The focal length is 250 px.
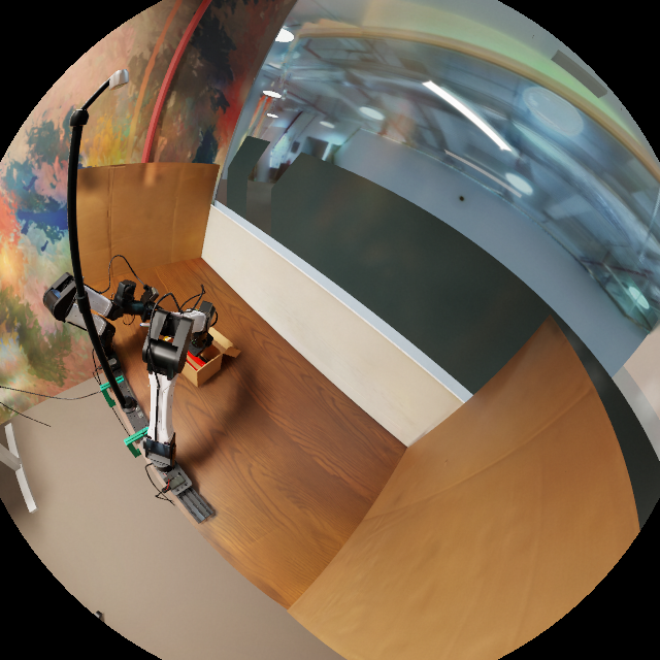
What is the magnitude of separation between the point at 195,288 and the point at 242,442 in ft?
2.893

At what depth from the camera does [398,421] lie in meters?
1.008

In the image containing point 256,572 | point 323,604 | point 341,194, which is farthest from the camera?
point 341,194

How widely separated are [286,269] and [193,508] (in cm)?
98.5

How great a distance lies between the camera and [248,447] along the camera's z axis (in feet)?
2.533

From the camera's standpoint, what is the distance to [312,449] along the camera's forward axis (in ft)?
2.832

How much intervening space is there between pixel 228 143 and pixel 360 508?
183.8cm

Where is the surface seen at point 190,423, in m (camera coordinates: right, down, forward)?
(-0.476, 0.318, 0.740)

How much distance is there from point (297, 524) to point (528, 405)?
28.37 inches

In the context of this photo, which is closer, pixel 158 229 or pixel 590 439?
pixel 590 439

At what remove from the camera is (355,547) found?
0.550m

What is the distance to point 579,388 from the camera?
10.80 inches

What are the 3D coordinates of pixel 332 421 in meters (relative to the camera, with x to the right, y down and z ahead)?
(0.010, 0.370, 0.990)

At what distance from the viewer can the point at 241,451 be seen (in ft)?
2.465

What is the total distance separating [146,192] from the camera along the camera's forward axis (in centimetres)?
90.6

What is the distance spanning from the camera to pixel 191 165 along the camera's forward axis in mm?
999

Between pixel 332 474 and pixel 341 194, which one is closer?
pixel 332 474

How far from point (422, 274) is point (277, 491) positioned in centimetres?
86.3

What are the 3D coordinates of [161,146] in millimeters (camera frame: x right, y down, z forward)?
(-814, -884, 813)

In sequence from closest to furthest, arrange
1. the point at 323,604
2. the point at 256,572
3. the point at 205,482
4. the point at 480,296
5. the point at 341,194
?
the point at 323,604, the point at 256,572, the point at 205,482, the point at 480,296, the point at 341,194

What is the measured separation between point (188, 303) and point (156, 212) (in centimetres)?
53.7

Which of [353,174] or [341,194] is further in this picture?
[341,194]

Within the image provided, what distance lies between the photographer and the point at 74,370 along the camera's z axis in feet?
3.511
